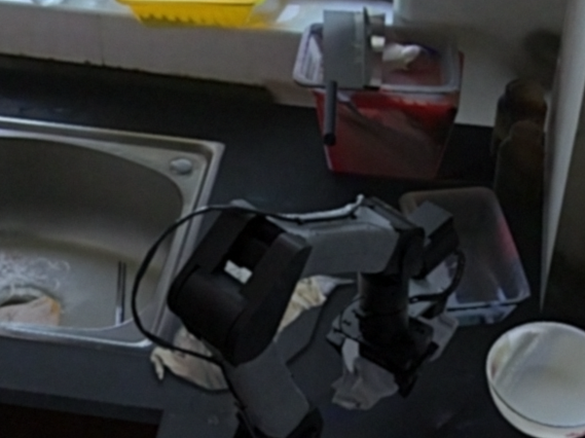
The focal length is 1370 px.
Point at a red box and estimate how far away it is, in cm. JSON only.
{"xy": [371, 129], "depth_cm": 189.6}
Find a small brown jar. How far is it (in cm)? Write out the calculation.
Location: (515, 189)
Edges: (512, 207), (527, 121)
Span in pixels = √((527 − 512)² + (207 − 121)²) = 87 px
Physical span ≈ 12.7 cm
Distance from the camera = focal length × physical span / span in pixels = 1370 × 12.7 / 87 = 200.0 cm
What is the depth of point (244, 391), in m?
1.371
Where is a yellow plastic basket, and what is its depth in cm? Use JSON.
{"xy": [223, 12], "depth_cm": 197.3}
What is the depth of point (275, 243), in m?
1.252
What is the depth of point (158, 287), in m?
1.822
